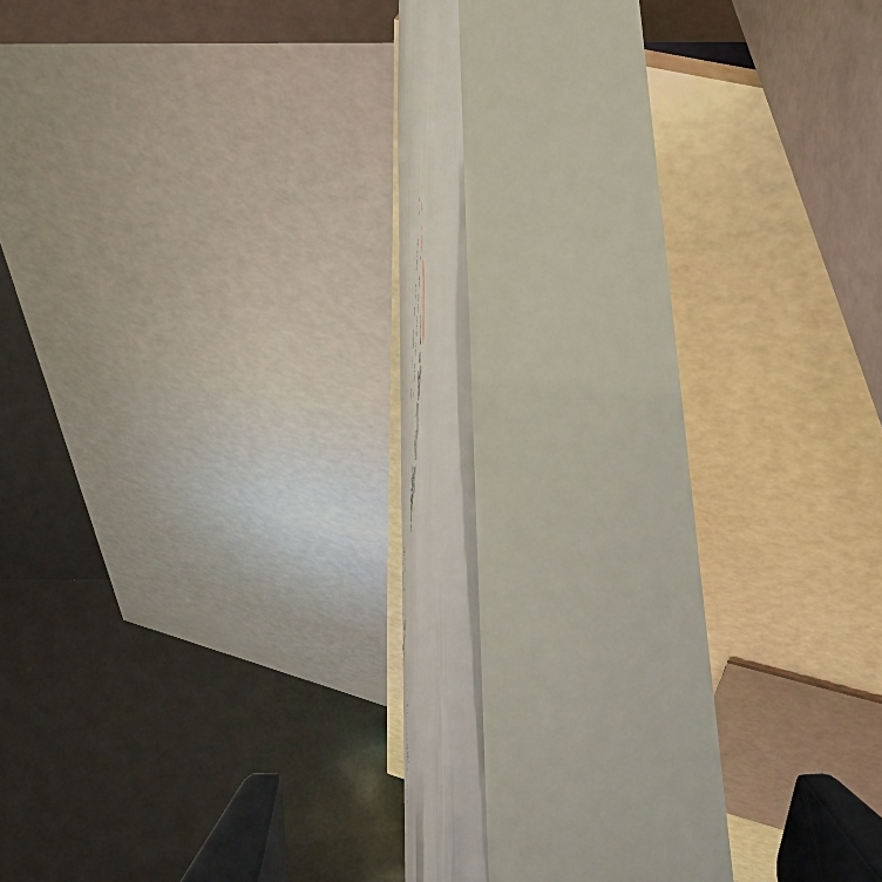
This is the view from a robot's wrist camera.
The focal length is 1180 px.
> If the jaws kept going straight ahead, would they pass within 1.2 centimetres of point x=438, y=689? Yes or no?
no
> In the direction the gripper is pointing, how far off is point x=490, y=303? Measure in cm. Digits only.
1.5
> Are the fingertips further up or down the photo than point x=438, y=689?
down
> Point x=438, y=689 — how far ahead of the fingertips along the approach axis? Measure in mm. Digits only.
47
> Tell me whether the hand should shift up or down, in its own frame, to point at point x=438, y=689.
down
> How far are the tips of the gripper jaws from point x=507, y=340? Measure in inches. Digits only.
1.9
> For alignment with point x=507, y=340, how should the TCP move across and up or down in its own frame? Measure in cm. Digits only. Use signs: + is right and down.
[-0.4, -4.6]
